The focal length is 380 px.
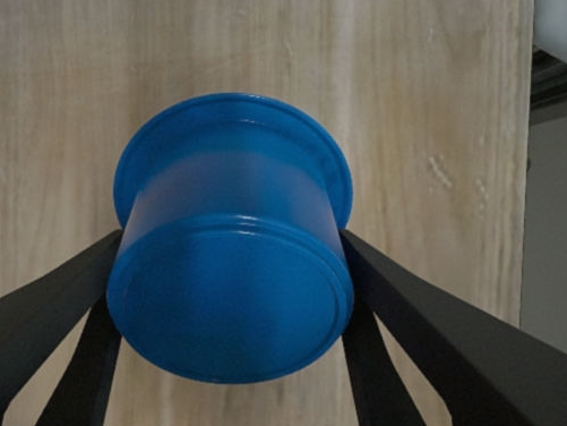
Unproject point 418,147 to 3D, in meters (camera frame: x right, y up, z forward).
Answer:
(0.081, 0.040, 0.248)

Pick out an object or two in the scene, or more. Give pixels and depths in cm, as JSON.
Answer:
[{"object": "blue container", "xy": [242, 206], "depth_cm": 7.7}]

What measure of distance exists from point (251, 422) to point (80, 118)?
217 mm

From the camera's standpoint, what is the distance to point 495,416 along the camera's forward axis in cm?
5.0

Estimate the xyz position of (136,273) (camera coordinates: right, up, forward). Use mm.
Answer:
(-32, -13, 81)

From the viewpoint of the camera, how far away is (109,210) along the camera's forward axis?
22.7cm

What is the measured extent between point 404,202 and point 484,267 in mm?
65

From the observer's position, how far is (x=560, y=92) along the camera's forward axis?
2.110 feet

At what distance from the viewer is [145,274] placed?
81 millimetres

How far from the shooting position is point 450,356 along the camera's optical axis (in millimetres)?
58

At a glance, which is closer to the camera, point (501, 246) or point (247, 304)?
point (247, 304)

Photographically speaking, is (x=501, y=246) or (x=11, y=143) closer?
(x=11, y=143)

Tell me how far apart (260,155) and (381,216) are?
0.543 ft

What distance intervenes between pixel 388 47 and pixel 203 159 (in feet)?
0.634

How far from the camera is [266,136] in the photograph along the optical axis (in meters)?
0.106

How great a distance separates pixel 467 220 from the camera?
25.4cm

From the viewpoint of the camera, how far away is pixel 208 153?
0.310 feet
